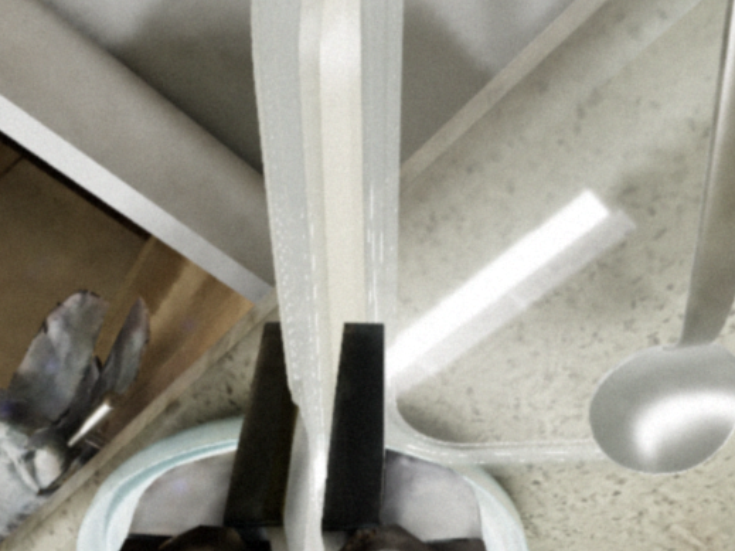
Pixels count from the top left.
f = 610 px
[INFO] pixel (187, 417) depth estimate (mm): 228
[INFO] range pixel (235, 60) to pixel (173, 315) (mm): 291
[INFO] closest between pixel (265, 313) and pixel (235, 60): pixel (265, 313)
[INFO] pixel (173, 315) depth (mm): 519
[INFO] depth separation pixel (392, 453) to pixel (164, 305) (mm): 496
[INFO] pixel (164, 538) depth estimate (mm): 70
